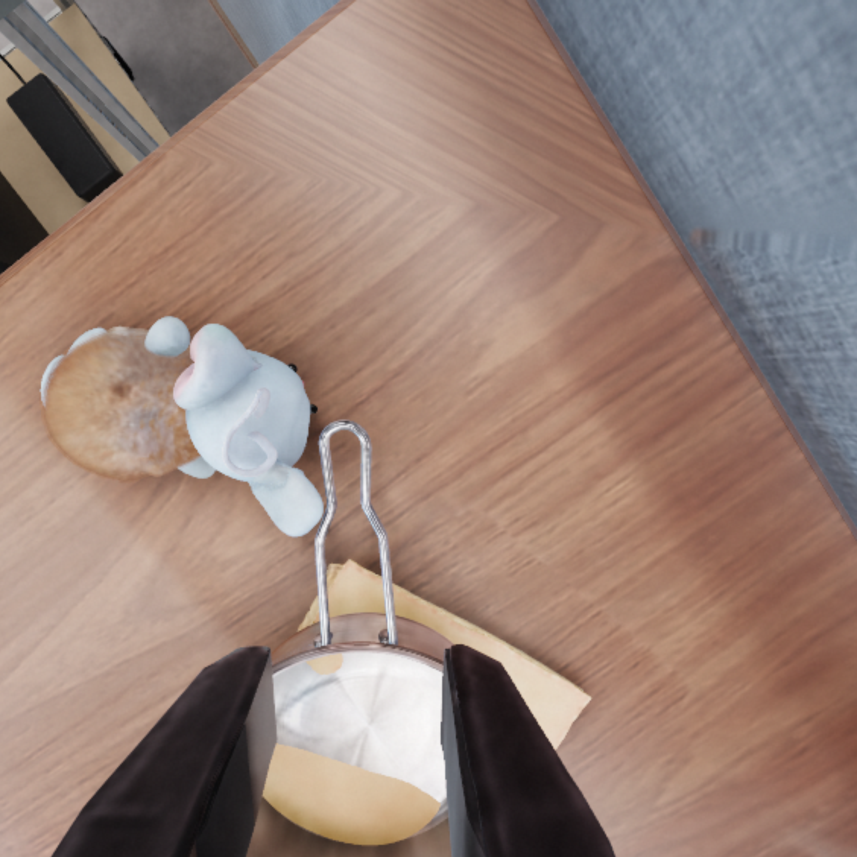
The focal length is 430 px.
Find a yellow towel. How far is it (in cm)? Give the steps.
Position in the image: (348, 810)
Edge pixels: (338, 840), (360, 767)
Apparent size = √((360 - 338)² + (840 - 767)²) = 76 px
True size ≈ 2.7 cm
Depth = focal length × true size / apparent size = 430 × 2.7 / 76 = 15.3 cm
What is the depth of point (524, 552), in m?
0.156
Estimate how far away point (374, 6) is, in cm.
13.4
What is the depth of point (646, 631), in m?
0.160
